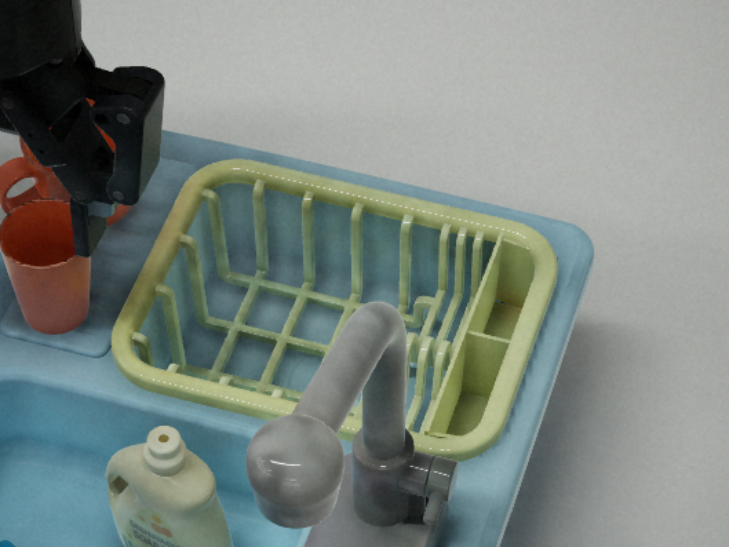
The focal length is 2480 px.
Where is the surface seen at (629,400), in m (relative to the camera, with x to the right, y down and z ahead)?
(0.131, 0.063, 1.228)

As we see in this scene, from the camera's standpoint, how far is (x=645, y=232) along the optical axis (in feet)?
4.268

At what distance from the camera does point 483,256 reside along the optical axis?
118.4cm

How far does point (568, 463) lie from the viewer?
47.33 inches

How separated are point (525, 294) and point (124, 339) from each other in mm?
196

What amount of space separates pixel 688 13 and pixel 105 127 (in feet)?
1.661

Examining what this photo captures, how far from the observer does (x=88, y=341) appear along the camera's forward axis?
1123 millimetres

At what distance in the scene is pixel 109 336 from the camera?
1.125 m

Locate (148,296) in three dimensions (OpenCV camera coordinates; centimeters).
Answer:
(-9.9, 1.1, 113.4)

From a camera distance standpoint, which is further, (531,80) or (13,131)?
(531,80)

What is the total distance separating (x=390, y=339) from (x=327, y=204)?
0.270 meters

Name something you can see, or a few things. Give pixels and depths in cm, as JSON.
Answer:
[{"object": "orange cup", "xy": [44, 230], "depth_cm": 111.9}, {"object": "yellow-green dish rack", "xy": [467, 405], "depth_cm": 115.0}, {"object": "grey toy faucet", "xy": [392, 506], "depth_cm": 102.9}]

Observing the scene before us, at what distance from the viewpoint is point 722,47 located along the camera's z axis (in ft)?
4.566

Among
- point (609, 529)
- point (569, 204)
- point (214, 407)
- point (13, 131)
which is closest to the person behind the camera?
point (13, 131)

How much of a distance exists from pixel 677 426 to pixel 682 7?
11.87 inches

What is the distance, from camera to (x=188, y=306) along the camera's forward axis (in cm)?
119.5

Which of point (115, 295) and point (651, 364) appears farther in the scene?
point (651, 364)

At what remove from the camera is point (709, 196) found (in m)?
1.317
